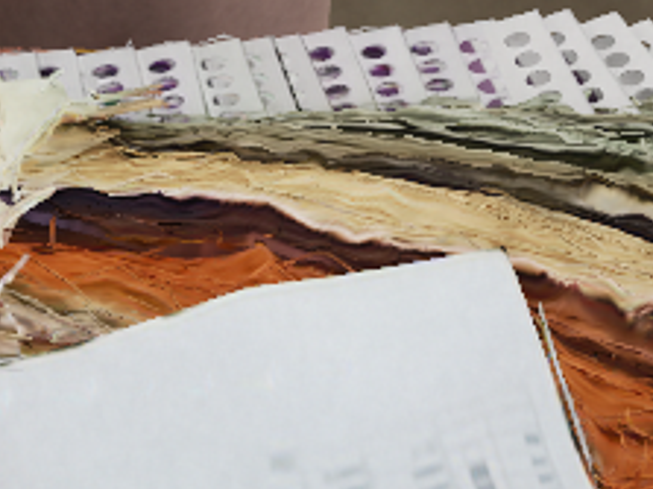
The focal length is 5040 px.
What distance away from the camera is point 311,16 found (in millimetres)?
2202

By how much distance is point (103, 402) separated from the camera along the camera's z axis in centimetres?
179.2

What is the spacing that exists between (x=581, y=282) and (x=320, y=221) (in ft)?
0.325

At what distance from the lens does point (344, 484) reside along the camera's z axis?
179.0 cm

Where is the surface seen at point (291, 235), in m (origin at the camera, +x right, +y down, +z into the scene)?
(-0.013, -0.003, 1.863)

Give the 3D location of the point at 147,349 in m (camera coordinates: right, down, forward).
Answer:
(-0.064, 0.038, 1.802)

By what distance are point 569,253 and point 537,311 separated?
0.099 feet

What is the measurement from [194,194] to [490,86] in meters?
0.180

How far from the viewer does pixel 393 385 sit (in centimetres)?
180.6

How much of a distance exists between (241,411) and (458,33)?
0.947 feet

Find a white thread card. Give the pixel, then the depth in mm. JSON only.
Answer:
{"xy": [244, 92], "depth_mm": 1982}

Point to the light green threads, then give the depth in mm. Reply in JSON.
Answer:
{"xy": [645, 171], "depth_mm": 1918}

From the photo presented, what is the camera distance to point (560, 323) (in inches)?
72.62

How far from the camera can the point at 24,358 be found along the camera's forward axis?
179.6 cm

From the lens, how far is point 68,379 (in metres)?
1.795

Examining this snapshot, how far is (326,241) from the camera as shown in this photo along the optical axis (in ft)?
6.109
